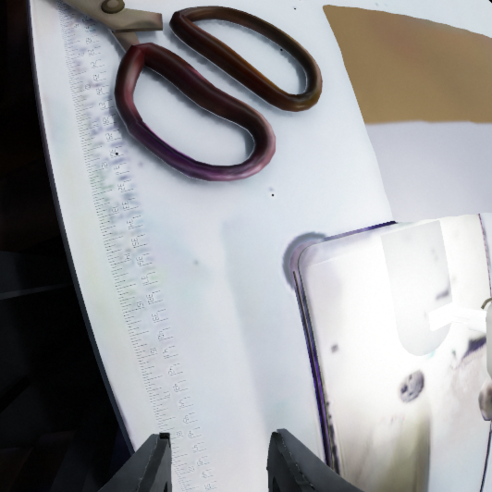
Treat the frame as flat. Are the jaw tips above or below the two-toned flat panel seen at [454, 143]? below
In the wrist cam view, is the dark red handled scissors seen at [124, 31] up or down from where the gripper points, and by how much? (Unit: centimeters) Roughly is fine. up 16 cm
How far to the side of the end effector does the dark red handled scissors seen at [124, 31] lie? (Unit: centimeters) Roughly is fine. left 5 cm
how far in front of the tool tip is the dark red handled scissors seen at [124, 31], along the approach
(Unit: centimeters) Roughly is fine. approximately 13 cm
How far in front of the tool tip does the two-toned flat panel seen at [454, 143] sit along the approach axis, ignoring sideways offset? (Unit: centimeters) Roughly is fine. approximately 16 cm
